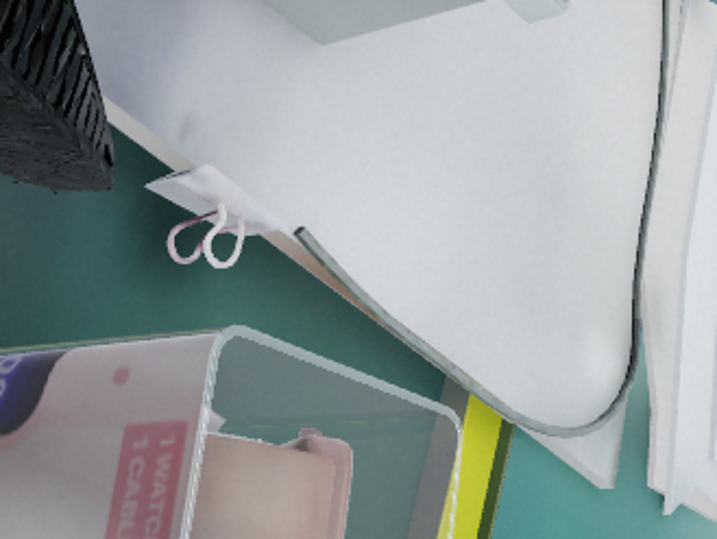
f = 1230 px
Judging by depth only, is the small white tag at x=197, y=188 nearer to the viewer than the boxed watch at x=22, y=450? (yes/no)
No
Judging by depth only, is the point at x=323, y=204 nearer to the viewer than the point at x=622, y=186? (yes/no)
Yes
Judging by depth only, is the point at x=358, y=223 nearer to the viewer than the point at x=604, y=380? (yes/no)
Yes
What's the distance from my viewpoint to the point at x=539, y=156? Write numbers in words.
Five hundred sixty-five millimetres
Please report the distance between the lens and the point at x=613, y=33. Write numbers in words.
Six hundred thirty-seven millimetres
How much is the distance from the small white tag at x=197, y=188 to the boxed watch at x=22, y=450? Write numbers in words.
One hundred forty millimetres
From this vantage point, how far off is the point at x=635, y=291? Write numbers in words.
Six hundred seventeen millimetres
